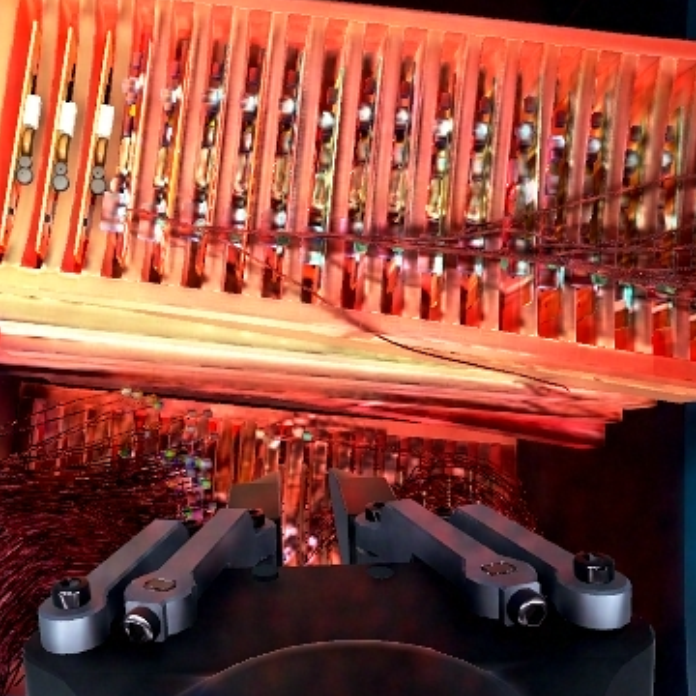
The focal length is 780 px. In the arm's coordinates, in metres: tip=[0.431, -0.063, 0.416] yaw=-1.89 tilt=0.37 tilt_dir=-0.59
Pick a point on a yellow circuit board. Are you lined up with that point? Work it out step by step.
Yellow circuit board: at (95, 165)
Where the gripper would land: (244, 508)
Gap right in the picture ≈ -0.074 m
Gap up in the picture ≈ 0.150 m
Picture right, in the arm's axes = (cos(yaw), sin(yaw)) = (cos(-1.89), sin(-1.89)) = (-0.314, -0.949)
Picture up, in the arm's axes = (-sin(yaw), cos(yaw)) = (0.949, -0.314)
Move = gap right × picture right + gap up × picture up = -0.074 × (-0.314, -0.949) + 0.150 × (0.949, -0.314) = (0.166, 0.023) m
Target = tip + move = (0.431, -0.063) + (0.166, 0.023) = (0.597, -0.040) m
Length of the move = √(0.166² + 0.023²) = 0.168 m
Lined up (within 0.02 m)? 0.168 ≥ 0.02, so no
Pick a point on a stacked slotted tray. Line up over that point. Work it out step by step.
Stacked slotted tray: at (78, 321)
Where the gripper would land: (244, 508)
Gap right in the picture ≈ -0.089 m
Gap up in the picture ≈ 0.091 m
Picture right, in the arm's axes = (cos(yaw), sin(yaw)) = (cos(-1.89), sin(-1.89)) = (-0.314, -0.949)
Picture up, in the arm's axes = (-sin(yaw), cos(yaw)) = (0.949, -0.314)
Move = gap right × picture right + gap up × picture up = -0.089 × (-0.314, -0.949) + 0.091 × (0.949, -0.314) = (0.114, 0.056) m
Target = tip + move = (0.431, -0.063) + (0.114, 0.056) = (0.545, -0.007) m
Length of the move = √(0.114² + 0.056²) = 0.127 m
Lined up already (within 0.02 m)? 0.127 ≥ 0.02, so no
